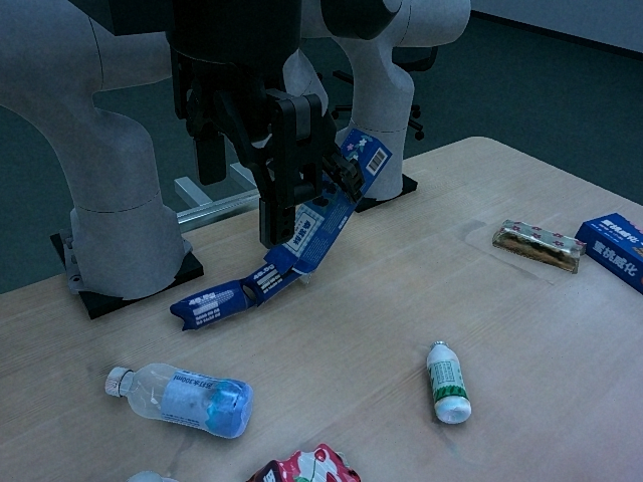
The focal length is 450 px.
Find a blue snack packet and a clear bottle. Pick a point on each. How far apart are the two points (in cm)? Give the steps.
Blue snack packet: at (266, 276), depth ~ 66.4 cm
Clear bottle: at (163, 387), depth ~ 49.3 cm
Difference across the image ~ 14.1 cm
Depth difference = 66.4 - 49.3 = 17.1 cm
Total distance = sqrt(difference across the image**2 + depth difference**2) = sqrt(14.1**2 + 17.1**2) = 22.2 cm
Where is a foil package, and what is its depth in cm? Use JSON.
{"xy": [529, 240], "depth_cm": 80.4}
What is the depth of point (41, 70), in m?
0.45
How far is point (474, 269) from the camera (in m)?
0.78
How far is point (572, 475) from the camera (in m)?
0.51
